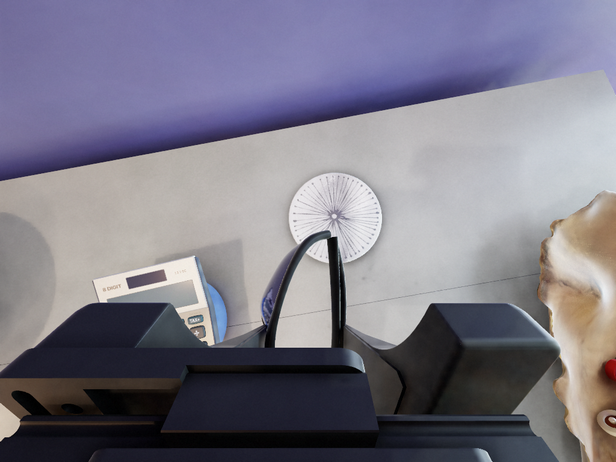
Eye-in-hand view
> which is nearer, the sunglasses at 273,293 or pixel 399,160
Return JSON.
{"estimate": "sunglasses at 273,293"}
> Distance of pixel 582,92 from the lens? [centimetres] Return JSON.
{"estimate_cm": 27.5}
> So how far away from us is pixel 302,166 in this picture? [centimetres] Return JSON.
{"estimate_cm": 27.7}
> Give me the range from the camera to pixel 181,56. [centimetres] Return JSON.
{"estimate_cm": 20.5}
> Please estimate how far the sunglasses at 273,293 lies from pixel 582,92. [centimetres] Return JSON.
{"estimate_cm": 42.7}
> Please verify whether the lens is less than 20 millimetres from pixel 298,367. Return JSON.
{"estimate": false}
